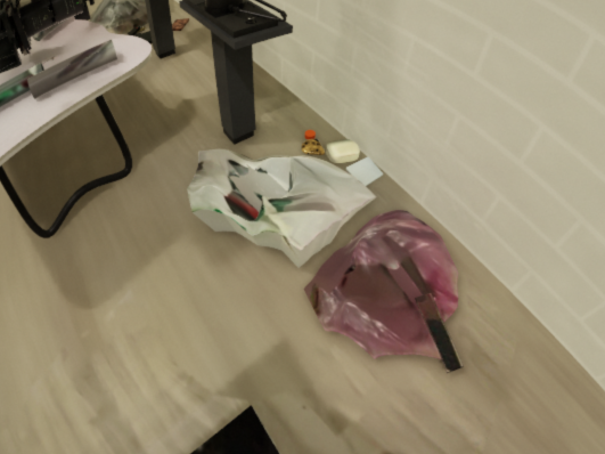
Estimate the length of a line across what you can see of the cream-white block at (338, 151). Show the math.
Physical span ~ 6.7 cm
Edges: (326, 151), (360, 151)
Apparent span = 360 - 326 = 34 px
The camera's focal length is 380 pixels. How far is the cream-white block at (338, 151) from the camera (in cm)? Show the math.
Depth = focal length * physical span / apparent span = 380 * 6.7 / 34 = 74.9 cm
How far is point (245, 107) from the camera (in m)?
0.663
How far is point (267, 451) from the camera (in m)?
0.207
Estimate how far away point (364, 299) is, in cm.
53.6
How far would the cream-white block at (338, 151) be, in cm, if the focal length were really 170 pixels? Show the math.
Depth = focal length * physical span / apparent span = 170 * 6.7 / 34 = 33.5 cm
